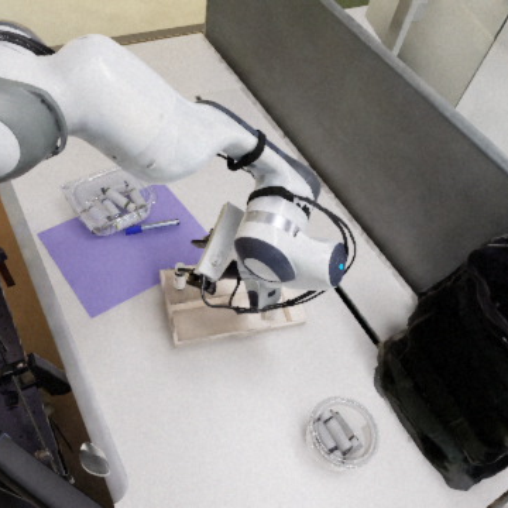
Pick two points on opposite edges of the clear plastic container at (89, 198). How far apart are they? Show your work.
Actual size ≈ 15.5 cm
Edges: (100, 170), (122, 229)
Size in the image = √((122 - 100)² + (229 - 170)²) = 63 px
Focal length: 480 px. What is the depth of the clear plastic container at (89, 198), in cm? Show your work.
Distance = focal length · actual size / size in the image = 480 · 15.5 / 63 = 118.1 cm
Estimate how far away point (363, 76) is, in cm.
105.7
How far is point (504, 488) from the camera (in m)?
0.911
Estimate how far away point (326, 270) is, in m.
0.708
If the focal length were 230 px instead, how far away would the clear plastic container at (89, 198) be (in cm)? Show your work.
Distance = focal length · actual size / size in the image = 230 · 15.5 / 63 = 56.6 cm
